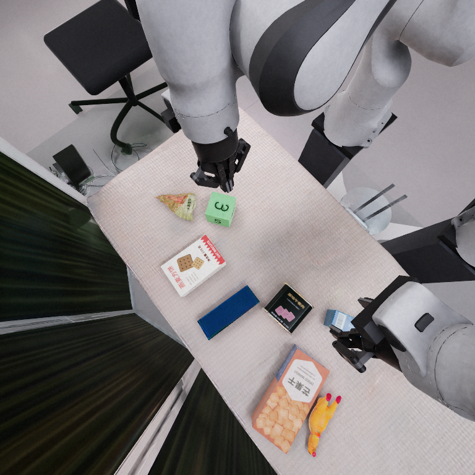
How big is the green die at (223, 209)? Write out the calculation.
True size ≈ 7.5 cm
Edge pixels: (207, 205), (233, 212)
Size in the image = sqrt((233 - 207)^2 + (212 - 205)^2) = 27 px
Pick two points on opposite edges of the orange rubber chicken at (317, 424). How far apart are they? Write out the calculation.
True size ≈ 13.3 cm
Edge pixels: (308, 446), (330, 395)
Size in the image = sqrt((330 - 308)^2 + (446 - 395)^2) = 56 px
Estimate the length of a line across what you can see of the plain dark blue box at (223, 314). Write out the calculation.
True size ≈ 16.1 cm
Edge pixels: (202, 330), (253, 292)
Size in the image = sqrt((253 - 202)^2 + (330 - 292)^2) = 64 px
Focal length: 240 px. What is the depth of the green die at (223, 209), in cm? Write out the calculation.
Distance = focal length * true size / size in the image = 240 * 7.5 / 27 = 66.7 cm
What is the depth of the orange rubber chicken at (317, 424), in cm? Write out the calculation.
Distance = focal length * true size / size in the image = 240 * 13.3 / 56 = 57.0 cm
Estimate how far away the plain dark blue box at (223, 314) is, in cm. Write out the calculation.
Distance = focal length * true size / size in the image = 240 * 16.1 / 64 = 60.4 cm
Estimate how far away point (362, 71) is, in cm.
55.9
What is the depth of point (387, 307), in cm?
26.5
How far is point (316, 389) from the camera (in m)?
0.567
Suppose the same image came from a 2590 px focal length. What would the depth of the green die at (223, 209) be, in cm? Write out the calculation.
Distance = focal length * true size / size in the image = 2590 * 7.5 / 27 = 719.4 cm
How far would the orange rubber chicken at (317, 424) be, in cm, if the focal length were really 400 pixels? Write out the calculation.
Distance = focal length * true size / size in the image = 400 * 13.3 / 56 = 95.0 cm
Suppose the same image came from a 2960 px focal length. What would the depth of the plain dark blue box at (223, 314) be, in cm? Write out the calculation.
Distance = focal length * true size / size in the image = 2960 * 16.1 / 64 = 744.6 cm
